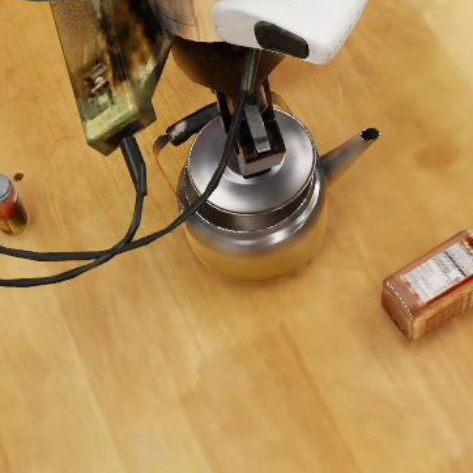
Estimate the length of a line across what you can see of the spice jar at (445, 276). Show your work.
Physical size ~ 5.3 cm
Opposite edges: (429, 250), (466, 310)
Apparent size = sqrt((466 - 429)**2 + (310 - 250)**2) = 70 px
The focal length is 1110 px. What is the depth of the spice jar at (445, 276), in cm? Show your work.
Distance = focal length * physical size / apparent size = 1110 * 5.3 / 70 = 84.0 cm
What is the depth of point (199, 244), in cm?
83.0
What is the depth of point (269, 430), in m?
0.803
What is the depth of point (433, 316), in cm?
79.2
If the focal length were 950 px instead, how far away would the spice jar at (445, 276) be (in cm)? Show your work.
Distance = focal length * physical size / apparent size = 950 * 5.3 / 70 = 71.9 cm
